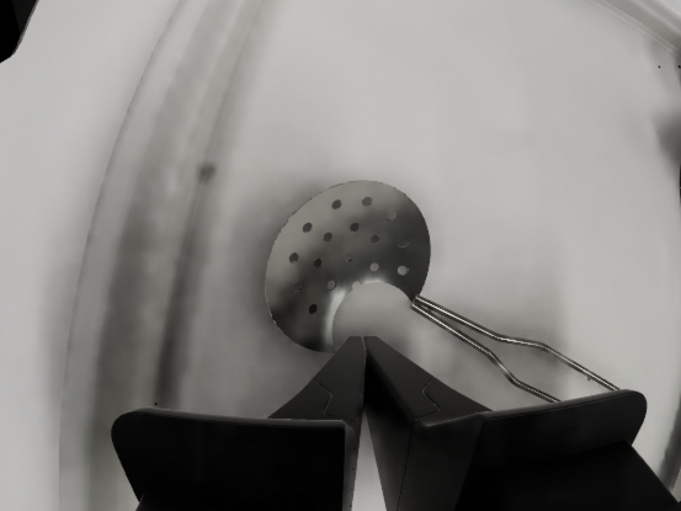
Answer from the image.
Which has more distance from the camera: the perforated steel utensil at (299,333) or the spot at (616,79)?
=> Between the spot at (616,79) and the perforated steel utensil at (299,333), the more distant from the lens is the spot at (616,79).
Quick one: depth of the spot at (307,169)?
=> The depth of the spot at (307,169) is 11.9 cm.
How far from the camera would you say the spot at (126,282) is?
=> Looking through the camera, the spot at (126,282) is about 9.4 cm away.
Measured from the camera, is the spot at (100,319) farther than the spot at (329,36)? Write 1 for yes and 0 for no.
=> 0
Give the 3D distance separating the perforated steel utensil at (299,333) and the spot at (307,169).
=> Measured in 3D, the distance from the perforated steel utensil at (299,333) to the spot at (307,169) is 5.2 cm.
